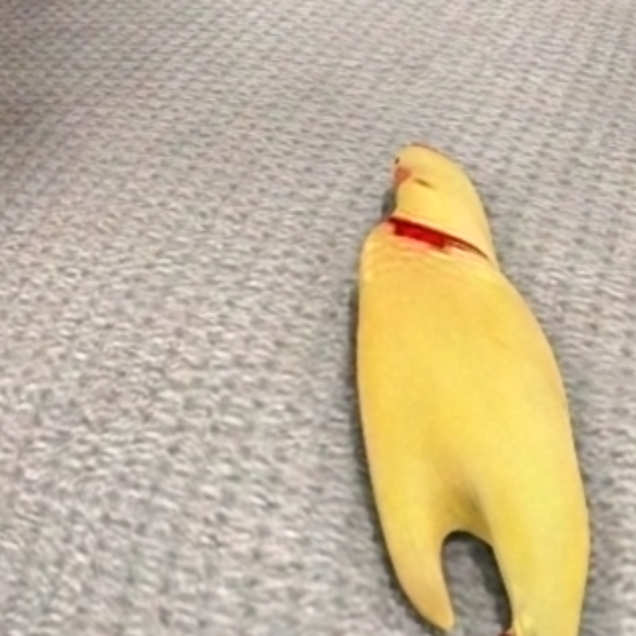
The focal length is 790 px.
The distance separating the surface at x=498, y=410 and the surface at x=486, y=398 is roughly 0.4 centimeters.
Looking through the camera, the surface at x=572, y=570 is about 17.4 centimeters away.
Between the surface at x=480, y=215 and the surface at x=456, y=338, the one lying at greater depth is the surface at x=480, y=215.
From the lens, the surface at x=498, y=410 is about 19.4 centimeters away.
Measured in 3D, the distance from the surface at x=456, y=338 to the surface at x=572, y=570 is 6.8 centimeters.
